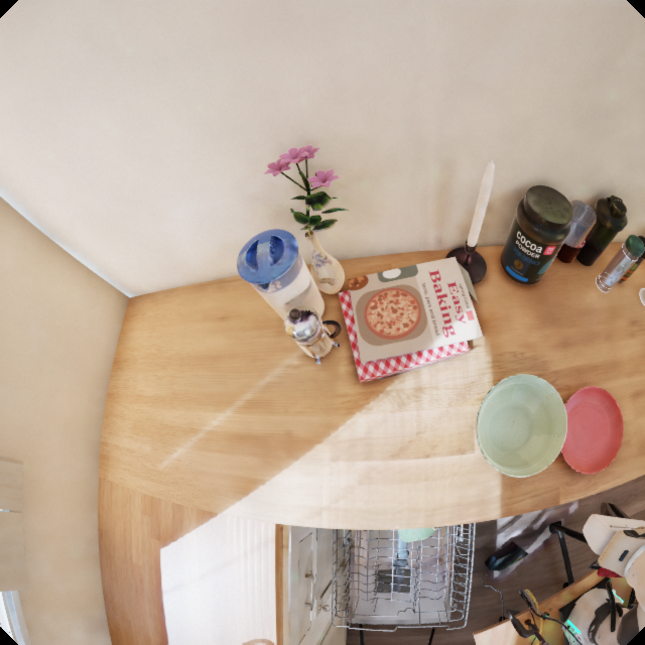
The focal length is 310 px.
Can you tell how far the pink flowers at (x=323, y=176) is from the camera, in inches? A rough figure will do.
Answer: approximately 18 inches
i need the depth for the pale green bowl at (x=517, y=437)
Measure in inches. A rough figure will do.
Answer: approximately 20 inches
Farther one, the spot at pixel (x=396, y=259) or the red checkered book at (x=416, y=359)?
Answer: the spot at pixel (x=396, y=259)
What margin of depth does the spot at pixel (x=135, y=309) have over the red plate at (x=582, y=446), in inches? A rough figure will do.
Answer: approximately 20 inches
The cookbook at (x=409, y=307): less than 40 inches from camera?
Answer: yep
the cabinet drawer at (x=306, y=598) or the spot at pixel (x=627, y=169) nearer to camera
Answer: the spot at pixel (x=627, y=169)
